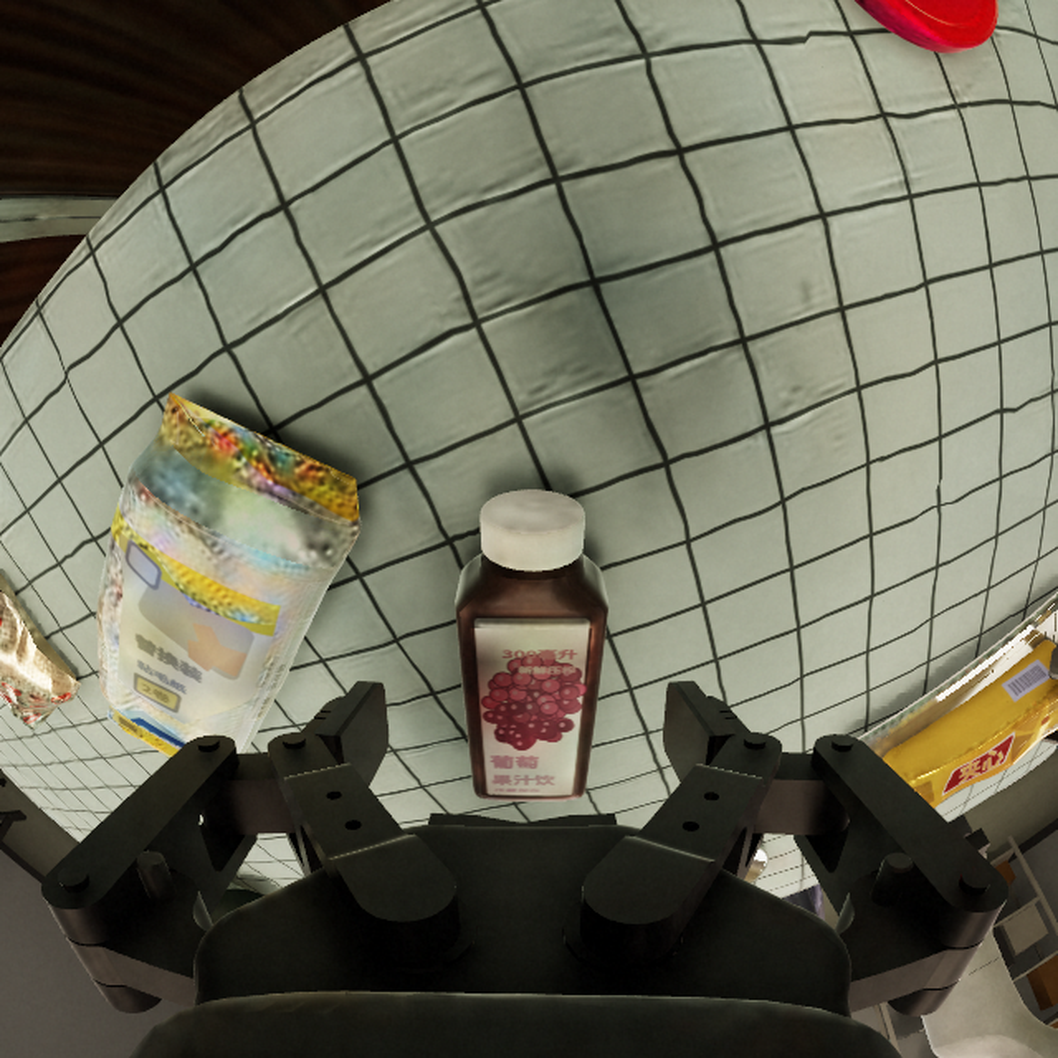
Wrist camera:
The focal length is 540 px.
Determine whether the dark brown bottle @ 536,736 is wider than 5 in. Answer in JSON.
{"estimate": false}

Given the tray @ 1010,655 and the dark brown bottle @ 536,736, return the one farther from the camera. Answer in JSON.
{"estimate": "tray"}

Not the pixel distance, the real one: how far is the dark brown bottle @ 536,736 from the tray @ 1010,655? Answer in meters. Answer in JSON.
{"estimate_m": 0.333}

